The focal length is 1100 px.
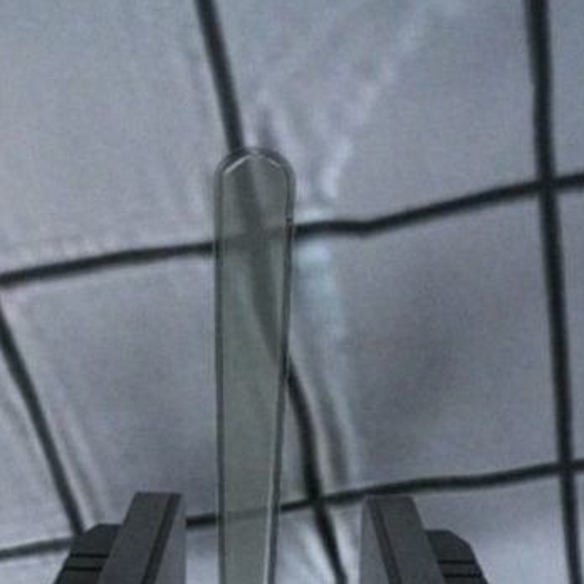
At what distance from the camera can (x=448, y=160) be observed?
0.458 feet

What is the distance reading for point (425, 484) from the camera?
0.167 metres

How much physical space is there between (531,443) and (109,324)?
0.065m

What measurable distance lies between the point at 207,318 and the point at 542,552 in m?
0.069

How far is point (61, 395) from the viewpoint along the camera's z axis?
15.8 centimetres

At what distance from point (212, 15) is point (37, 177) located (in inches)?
1.21

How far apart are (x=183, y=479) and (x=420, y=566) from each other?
4.7 cm

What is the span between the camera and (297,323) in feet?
0.499

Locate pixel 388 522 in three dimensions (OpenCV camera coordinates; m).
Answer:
(0.013, 0.031, 0.144)

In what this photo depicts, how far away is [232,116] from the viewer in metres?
0.137

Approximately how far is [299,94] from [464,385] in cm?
5.0

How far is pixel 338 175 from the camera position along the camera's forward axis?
14.1 centimetres

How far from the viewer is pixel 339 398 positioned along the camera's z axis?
15.8cm

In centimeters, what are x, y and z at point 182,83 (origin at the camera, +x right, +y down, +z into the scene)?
(-1.3, -2.5, 13.4)

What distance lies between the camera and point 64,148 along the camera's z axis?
0.139 meters

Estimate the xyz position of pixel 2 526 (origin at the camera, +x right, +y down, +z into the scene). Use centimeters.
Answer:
(-4.5, 3.7, 16.9)

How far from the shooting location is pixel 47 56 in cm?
13.2
